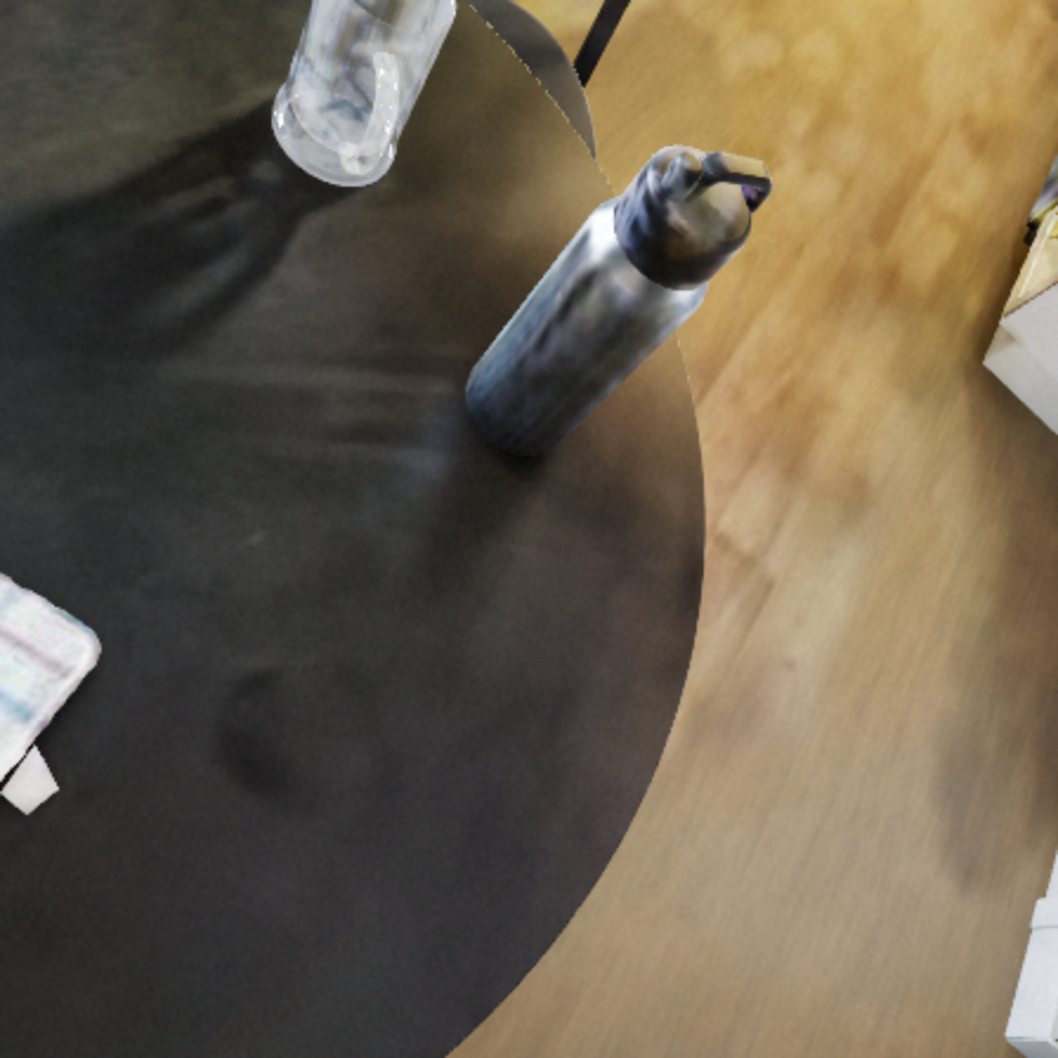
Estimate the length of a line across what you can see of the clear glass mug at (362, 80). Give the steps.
Physical size ≈ 8.7 cm
Edge pixels: (295, 55), (415, 100)
Size in pixels = √((415 - 295)² + (100 - 55)²) = 128 px
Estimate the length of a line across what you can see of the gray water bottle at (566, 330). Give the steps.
Physical size ≈ 8.3 cm
Edge pixels: (531, 295), (620, 384)
Size in pixels = √((620 - 531)² + (384 - 295)²) = 126 px
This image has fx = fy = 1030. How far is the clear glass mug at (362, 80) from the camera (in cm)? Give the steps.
Distance from the camera = focal length × physical size / size in pixels = 1030 × 8.7 / 128 = 70.0 cm
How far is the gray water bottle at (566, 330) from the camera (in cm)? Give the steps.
Distance from the camera = focal length × physical size / size in pixels = 1030 × 8.3 / 126 = 67.8 cm
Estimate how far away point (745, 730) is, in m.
1.742
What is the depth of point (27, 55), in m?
0.710
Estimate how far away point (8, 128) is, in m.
0.685
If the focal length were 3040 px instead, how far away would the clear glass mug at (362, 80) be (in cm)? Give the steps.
Distance from the camera = focal length × physical size / size in pixels = 3040 × 8.7 / 128 = 206.6 cm
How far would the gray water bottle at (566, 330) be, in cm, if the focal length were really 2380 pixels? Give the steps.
Distance from the camera = focal length × physical size / size in pixels = 2380 × 8.3 / 126 = 156.8 cm
